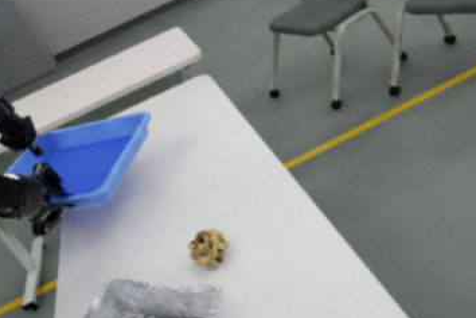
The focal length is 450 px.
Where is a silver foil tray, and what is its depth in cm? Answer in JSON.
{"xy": [136, 311], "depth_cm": 73.1}
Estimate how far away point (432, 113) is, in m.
2.115
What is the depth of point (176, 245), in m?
0.829
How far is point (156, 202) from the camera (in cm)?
96.9
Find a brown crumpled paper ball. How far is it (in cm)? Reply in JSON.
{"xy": [205, 249], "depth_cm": 73.0}
